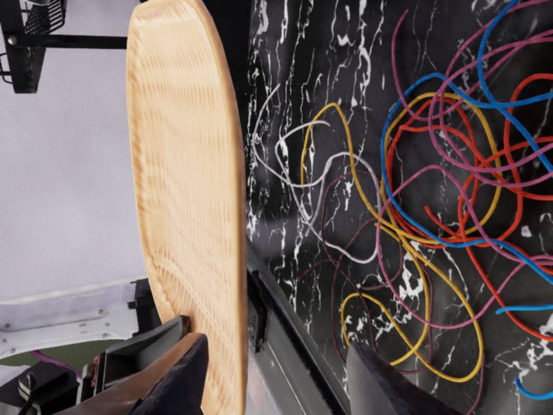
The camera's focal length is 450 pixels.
The front-to-back separation from the white cable at x=288, y=181 back to the surface at x=294, y=389 is 0.081 meters.
The 3D distance between the surface at x=446, y=408 and the blue cable at x=479, y=65 comes to 0.193 meters.
The distance between the lens and the black rack at x=26, y=61 is 0.424 meters.
